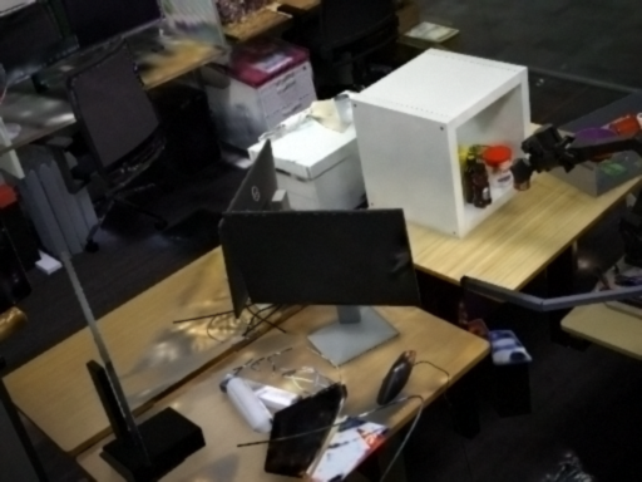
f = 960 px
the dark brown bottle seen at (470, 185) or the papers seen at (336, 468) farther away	the dark brown bottle
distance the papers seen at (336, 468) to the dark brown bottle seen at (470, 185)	106 cm
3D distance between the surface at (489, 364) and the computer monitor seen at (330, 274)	98 cm
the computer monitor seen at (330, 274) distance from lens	275 cm
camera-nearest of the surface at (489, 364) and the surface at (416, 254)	the surface at (416, 254)
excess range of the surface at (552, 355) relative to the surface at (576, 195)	65 cm
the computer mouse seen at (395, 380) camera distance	268 cm
